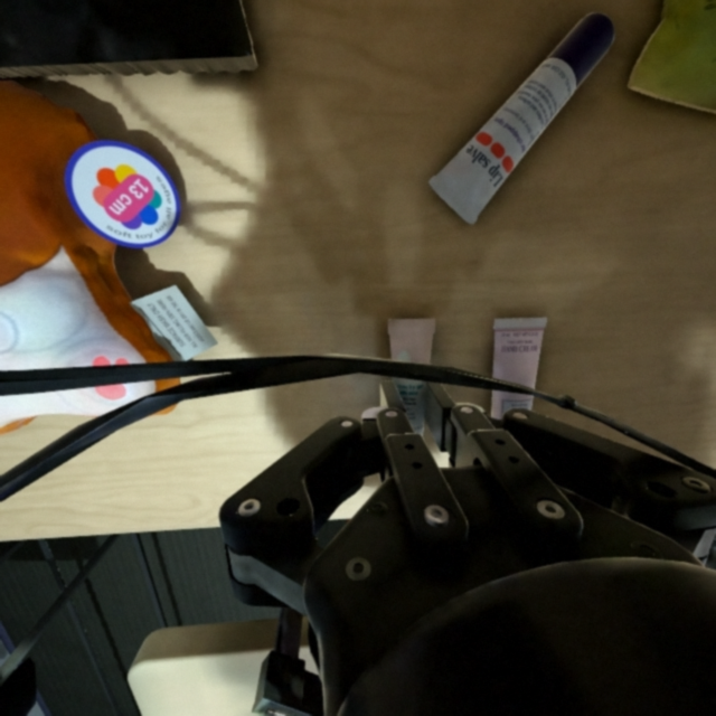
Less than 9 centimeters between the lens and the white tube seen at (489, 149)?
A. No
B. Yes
A.
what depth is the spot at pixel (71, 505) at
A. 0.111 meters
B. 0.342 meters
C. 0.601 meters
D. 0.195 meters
D.
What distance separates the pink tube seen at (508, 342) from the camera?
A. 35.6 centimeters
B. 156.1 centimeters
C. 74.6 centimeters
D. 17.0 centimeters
D.
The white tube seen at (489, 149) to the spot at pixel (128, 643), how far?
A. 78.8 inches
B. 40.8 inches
A.
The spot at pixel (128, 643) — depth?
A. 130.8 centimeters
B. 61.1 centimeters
A.
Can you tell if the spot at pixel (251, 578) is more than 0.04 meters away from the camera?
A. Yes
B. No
A.
